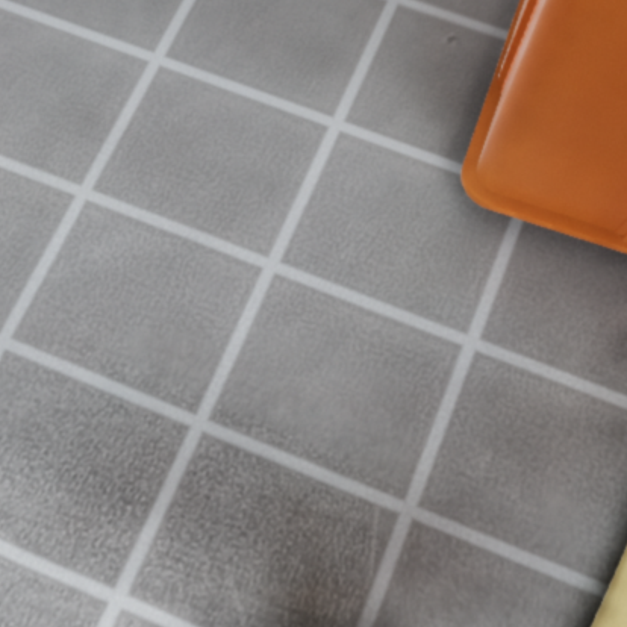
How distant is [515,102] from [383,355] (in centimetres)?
5.6

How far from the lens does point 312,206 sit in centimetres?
15.7

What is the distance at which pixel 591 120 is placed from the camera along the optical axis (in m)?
0.119

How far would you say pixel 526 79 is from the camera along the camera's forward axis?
11.8 centimetres

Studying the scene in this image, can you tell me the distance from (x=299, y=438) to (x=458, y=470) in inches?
1.34

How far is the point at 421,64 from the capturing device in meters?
0.169

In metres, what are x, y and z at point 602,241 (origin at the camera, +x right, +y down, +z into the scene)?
(0.063, -0.015, 0.147)

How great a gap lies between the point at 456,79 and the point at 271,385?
0.087 m

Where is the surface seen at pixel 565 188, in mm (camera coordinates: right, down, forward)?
(51, -25, 140)

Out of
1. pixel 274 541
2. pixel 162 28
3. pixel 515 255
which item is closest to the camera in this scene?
pixel 274 541

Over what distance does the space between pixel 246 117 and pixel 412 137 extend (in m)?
0.040

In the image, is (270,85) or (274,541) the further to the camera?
(270,85)

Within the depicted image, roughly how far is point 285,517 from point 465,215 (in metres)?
0.079

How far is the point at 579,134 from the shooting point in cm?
12.3

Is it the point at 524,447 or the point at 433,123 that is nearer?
the point at 524,447

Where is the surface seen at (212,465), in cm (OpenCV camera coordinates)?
(-2.1, 3.2, 13.8)

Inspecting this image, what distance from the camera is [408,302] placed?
0.490ft

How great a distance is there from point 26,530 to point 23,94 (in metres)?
0.103

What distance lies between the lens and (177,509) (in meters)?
0.135

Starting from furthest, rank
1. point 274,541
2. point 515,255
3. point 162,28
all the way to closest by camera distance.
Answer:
point 162,28, point 515,255, point 274,541

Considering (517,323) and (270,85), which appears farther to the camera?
(270,85)

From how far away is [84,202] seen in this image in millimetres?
158

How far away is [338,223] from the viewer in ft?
0.511
